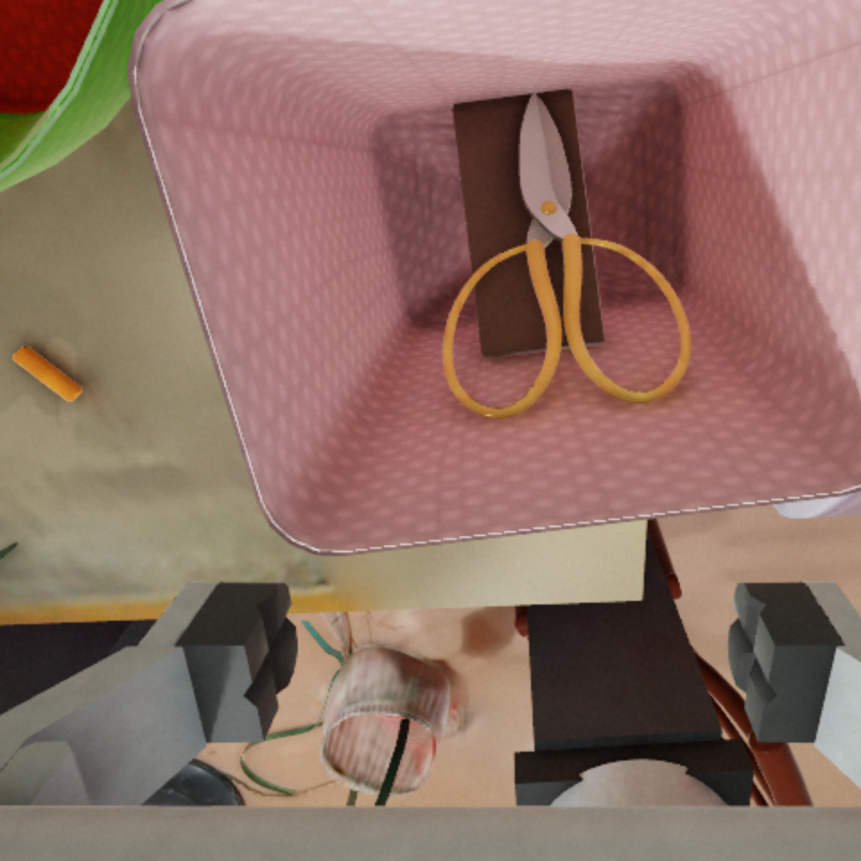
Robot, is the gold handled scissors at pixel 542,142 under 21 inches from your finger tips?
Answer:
Yes
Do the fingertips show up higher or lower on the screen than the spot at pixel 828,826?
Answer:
The fingertips are higher in the photo.
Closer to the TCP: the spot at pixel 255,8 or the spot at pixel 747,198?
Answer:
The spot at pixel 255,8 is nearer.
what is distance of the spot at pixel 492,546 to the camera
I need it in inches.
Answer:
It's roughly 21.0 inches from the lens.
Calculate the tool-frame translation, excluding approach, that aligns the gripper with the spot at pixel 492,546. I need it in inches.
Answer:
The in-plane displacement from the gripper axis to the spot at pixel 492,546 amounts to 0.9 inches left and 8.7 inches down.
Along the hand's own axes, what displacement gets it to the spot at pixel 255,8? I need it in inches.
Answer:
It's 2.9 inches left, 4.1 inches up and 5.0 inches forward.
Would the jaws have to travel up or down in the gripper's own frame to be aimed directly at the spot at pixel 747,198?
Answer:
To aim directly at the spot at pixel 747,198, the end effector must shift, in its own frame, up.
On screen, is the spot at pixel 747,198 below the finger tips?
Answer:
No.
